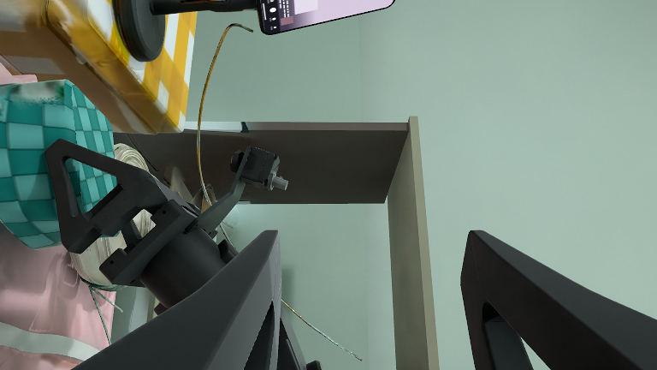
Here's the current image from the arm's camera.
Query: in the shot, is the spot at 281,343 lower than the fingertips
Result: Yes.
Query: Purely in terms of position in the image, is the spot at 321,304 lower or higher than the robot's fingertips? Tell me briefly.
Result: In the image, the spot at 321,304 appears lower than the robot's fingertips.
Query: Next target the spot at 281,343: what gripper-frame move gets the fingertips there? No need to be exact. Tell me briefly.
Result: Approximately 4 centimeters left, 19 centimeters down and 15 centimeters forward.
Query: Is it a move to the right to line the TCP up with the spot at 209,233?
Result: No
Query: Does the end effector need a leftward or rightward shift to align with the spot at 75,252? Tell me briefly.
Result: Left, I think.
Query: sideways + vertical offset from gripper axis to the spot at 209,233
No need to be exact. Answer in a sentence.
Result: In the gripper's own frame, pointing the fingers straight at the spot at 209,233 calls for a shift of 10 centimeters left and 17 centimeters down.
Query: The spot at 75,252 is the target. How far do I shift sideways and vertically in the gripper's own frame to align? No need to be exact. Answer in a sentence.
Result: The in-plane displacement from the gripper axis to the spot at 75,252 amounts to 17 centimeters left and 14 centimeters down.
